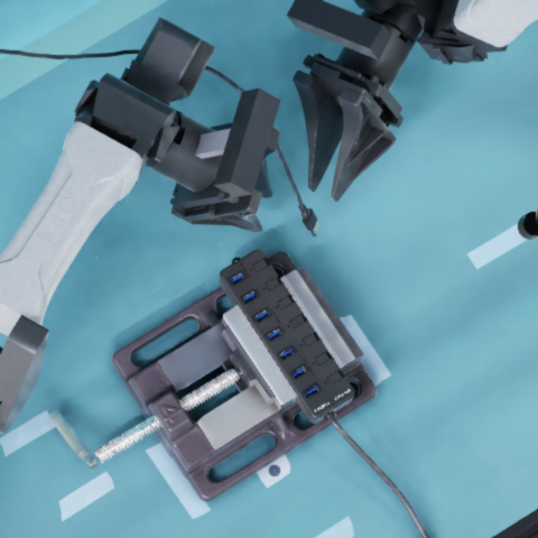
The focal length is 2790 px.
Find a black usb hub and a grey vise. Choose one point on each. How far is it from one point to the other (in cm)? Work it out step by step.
Black usb hub: pixel (239, 285), depth ≈ 255.2 cm
Grey vise: pixel (243, 361), depth ≈ 254.0 cm
Difference across the image ≈ 7.0 cm
Depth difference = 255.2 - 254.0 = 1.2 cm
Straight-line distance = sqrt(difference across the image^2 + depth difference^2) = sqrt(7.0^2 + 1.2^2) = 7.1 cm
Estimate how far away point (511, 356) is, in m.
2.62
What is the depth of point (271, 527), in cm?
255.6
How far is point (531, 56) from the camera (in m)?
2.69
